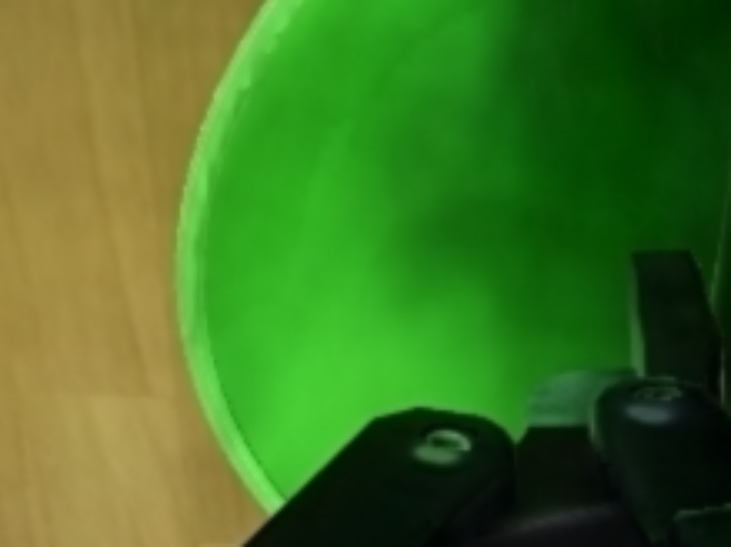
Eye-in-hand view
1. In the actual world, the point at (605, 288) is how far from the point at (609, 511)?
~7.8cm.
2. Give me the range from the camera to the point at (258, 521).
~28.6cm.
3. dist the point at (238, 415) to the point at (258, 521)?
~15.2cm.
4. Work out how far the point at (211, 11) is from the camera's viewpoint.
~18.7cm.
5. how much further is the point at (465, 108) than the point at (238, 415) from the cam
~2.9cm.
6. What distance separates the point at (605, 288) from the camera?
~18.9cm.
